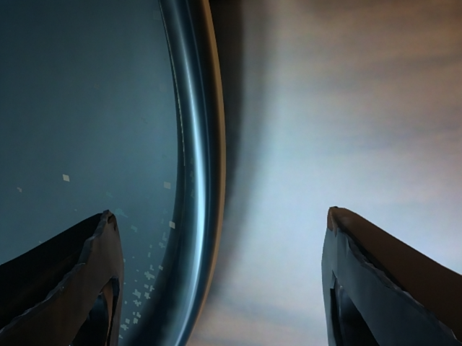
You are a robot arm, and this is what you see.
Question: Tell me the sideways offset of pixel (416, 109) relative to the end effector. I need it in cm.
Answer: Should be 4 centimetres to the right.

Question: I need to point straight at pixel (409, 92). How much left/right, how much up/down, in cm?
Answer: Move the gripper 4 centimetres to the right and 1 centimetre up.

Question: What lateral offset do the fingertips have to make up to be aligned with pixel (436, 213), in cm?
Answer: About 5 centimetres to the right, I think.

Question: What's the approach distance from the fingertips to pixel (416, 109), in cm?
Answer: I'd say 4 centimetres.

Question: Report the distance pixel (436, 213) lies ahead of the fingertips along the gripper's heading. I need it in cm.
Answer: Roughly 4 centimetres ahead of the tips.

Question: From the tips of the fingers, how far forward along the approach axis is pixel (409, 92), in cm?
Answer: About 4 centimetres, forward only.

